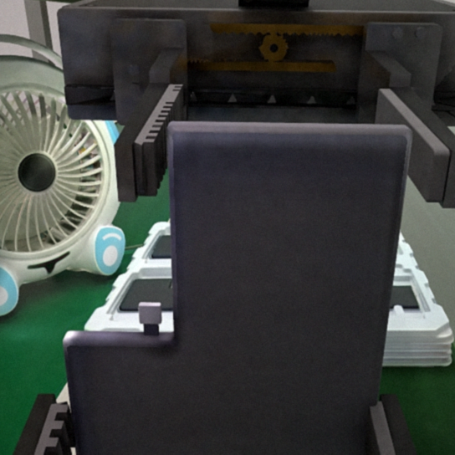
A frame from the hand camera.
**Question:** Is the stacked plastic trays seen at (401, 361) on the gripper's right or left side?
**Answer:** Right.

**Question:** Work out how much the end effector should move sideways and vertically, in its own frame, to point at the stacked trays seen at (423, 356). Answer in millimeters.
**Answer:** 159 millimeters to the right, 253 millimeters down.

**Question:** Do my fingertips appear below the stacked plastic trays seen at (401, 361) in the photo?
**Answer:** Yes.

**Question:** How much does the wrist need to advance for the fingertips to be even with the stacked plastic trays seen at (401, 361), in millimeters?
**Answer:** 250 millimeters.

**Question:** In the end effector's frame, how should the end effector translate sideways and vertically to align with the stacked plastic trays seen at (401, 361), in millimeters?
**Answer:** 143 millimeters to the right, 261 millimeters down.

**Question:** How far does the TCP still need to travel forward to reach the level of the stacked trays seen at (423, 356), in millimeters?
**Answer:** 248 millimeters.

